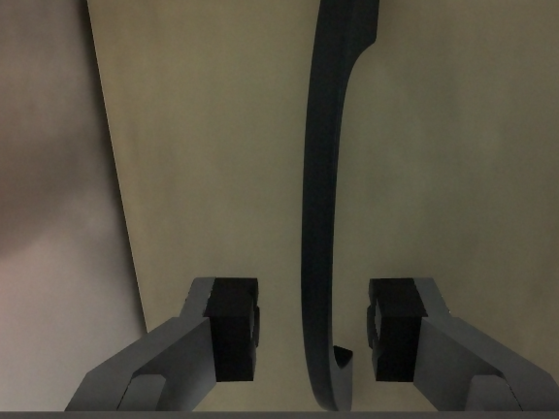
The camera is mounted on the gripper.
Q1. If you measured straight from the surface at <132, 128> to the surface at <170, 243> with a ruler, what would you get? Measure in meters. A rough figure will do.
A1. approximately 0.04 m

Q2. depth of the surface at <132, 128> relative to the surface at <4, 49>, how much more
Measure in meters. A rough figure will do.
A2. approximately 0.02 m

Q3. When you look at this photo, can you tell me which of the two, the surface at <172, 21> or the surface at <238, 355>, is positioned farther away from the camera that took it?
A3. the surface at <172, 21>

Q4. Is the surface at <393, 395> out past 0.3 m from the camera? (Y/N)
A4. N

